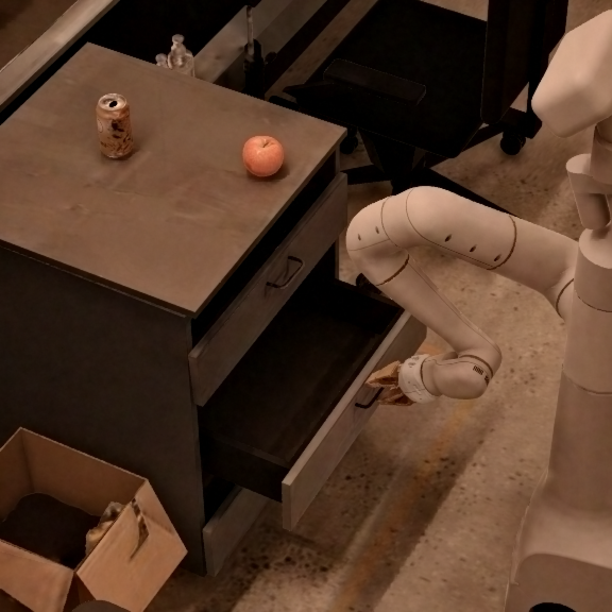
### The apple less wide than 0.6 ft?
yes

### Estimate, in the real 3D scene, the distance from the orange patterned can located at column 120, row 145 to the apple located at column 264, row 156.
~1.0 ft

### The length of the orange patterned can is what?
~0.4 ft

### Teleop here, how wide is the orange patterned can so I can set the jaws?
~0.2 ft

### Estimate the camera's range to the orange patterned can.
~12.3 ft

